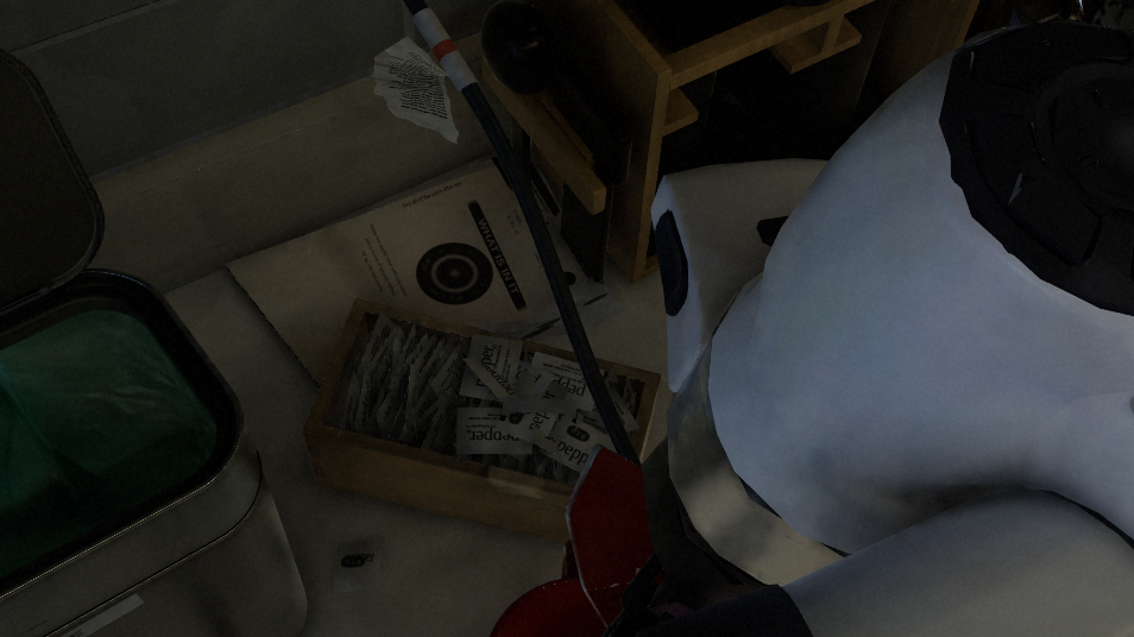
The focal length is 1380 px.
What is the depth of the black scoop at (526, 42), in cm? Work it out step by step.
Real span ≈ 4.2 cm
Endpoints: (487, 66), (551, 28)
Apparent span = √((551 − 487)² + (66 − 28)²) = 74 px
Distance from the camera = focal length × real span ÷ apparent span = 1380 × 4.2 ÷ 74 = 78.3 cm
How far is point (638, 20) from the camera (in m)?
0.739
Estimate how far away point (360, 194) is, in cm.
86.8
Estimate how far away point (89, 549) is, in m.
0.537
